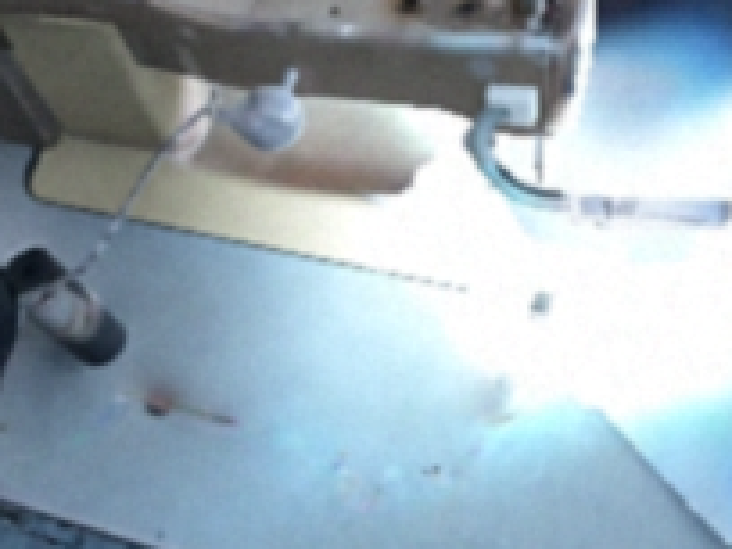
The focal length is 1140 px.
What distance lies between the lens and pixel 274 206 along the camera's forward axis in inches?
34.58

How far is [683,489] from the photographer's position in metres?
0.760

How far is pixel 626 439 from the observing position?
78.2 centimetres

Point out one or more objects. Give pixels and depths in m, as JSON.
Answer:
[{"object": "machine lamp", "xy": [687, 217], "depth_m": 0.690}]

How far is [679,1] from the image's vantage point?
0.895 metres

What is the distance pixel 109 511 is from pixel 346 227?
268 millimetres

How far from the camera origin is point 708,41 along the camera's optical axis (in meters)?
0.868

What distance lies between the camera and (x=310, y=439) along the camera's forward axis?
80.4 centimetres

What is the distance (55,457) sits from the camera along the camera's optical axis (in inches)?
32.26

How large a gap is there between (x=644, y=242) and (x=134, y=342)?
0.360 metres

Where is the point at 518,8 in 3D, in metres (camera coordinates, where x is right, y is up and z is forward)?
(0.080, 0.148, 0.658)

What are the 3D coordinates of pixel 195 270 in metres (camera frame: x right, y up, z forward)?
(-0.131, 0.002, 0.866)

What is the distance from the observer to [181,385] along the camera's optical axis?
2.724 feet
